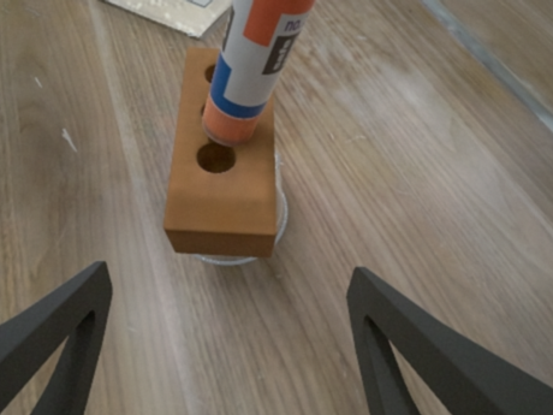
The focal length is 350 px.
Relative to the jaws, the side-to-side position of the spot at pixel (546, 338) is 20.0 centimetres right.
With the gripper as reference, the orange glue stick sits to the right.
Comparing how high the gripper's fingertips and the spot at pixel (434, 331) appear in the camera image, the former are higher.
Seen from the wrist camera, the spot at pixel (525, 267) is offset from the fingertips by 20.5 centimetres right.
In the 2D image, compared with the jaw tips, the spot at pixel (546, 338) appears lower.
